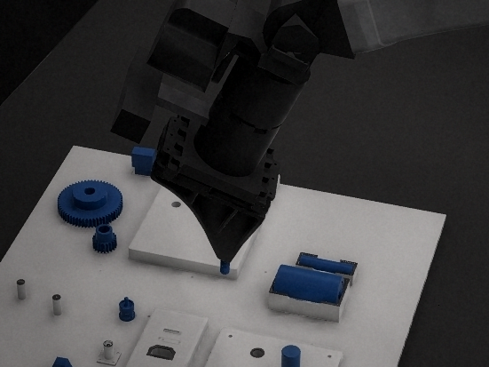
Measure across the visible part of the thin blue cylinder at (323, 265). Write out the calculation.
Physical size: about 5.0 cm
Edge pixels: (299, 260), (352, 271)
Apparent size = sqrt((352 - 299)^2 + (271 - 260)^2) = 54 px
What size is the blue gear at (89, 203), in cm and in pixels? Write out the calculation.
Physical size: about 6.3 cm
Edge pixels: (57, 203), (123, 203)
Apparent size = 123 - 57 = 66 px
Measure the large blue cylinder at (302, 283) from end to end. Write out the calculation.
Physical size: about 6.1 cm
Edge pixels: (275, 279), (342, 291)
Apparent size = sqrt((342 - 275)^2 + (291 - 279)^2) = 68 px
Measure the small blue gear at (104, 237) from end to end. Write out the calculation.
Physical size: about 2.7 cm
Edge pixels: (104, 223), (104, 253)
Apparent size = 253 - 223 = 30 px
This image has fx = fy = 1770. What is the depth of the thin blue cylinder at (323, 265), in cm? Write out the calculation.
Distance from the camera = focal length * physical size / apparent size = 1770 * 5.0 / 54 = 163.9 cm
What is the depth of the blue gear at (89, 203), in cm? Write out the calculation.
Distance from the camera = focal length * physical size / apparent size = 1770 * 6.3 / 66 = 169.0 cm
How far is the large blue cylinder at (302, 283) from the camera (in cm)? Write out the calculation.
Distance from the camera = focal length * physical size / apparent size = 1770 * 6.1 / 68 = 158.8 cm
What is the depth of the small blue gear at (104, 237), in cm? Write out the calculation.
Distance from the camera = focal length * physical size / apparent size = 1770 * 2.7 / 30 = 159.3 cm
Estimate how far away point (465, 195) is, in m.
1.745
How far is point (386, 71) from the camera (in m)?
1.913
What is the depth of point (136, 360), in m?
1.529
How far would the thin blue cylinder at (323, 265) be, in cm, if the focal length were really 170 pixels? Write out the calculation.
Distance from the camera = focal length * physical size / apparent size = 170 * 5.0 / 54 = 15.7 cm
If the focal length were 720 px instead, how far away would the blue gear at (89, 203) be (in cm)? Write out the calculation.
Distance from the camera = focal length * physical size / apparent size = 720 * 6.3 / 66 = 68.7 cm
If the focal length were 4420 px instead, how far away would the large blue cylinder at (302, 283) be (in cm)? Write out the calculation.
Distance from the camera = focal length * physical size / apparent size = 4420 * 6.1 / 68 = 396.5 cm
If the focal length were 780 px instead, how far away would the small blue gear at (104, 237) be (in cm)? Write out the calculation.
Distance from the camera = focal length * physical size / apparent size = 780 * 2.7 / 30 = 70.2 cm
